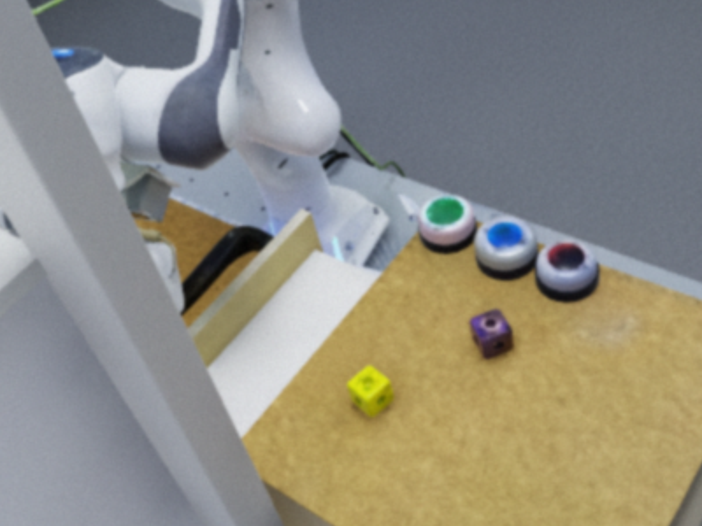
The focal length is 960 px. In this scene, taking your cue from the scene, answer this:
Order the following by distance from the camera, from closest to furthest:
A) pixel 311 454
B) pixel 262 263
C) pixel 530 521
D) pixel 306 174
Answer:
1. pixel 530 521
2. pixel 311 454
3. pixel 262 263
4. pixel 306 174

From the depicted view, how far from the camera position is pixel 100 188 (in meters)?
0.579

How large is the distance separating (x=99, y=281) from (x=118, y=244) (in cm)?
2.6

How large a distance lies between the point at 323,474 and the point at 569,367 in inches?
10.74

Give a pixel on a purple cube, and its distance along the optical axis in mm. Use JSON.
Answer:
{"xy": [492, 326], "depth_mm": 1011}

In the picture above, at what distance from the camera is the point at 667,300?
3.360ft

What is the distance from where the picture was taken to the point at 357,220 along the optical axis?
169.0cm

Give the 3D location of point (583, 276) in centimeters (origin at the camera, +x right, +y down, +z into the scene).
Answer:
(24.9, 1.4, 102.6)

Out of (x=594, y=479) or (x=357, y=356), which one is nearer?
(x=594, y=479)

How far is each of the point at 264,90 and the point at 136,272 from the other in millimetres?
816

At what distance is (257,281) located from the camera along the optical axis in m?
1.252

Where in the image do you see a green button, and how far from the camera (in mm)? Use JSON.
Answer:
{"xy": [439, 235], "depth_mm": 1110}

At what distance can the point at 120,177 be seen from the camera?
93.6cm

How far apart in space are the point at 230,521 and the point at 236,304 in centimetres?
43.5

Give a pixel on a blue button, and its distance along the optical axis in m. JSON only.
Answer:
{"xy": [506, 263], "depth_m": 1.064}

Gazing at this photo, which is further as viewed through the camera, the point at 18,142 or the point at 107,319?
the point at 107,319

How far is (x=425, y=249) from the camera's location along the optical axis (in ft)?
3.743

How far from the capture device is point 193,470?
789mm

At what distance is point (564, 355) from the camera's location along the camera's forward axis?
39.44 inches

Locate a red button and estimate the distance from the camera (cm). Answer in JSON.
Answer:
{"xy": [550, 283], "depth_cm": 103.8}

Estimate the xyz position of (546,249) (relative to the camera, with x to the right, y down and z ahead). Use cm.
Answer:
(21.5, -1.5, 105.6)
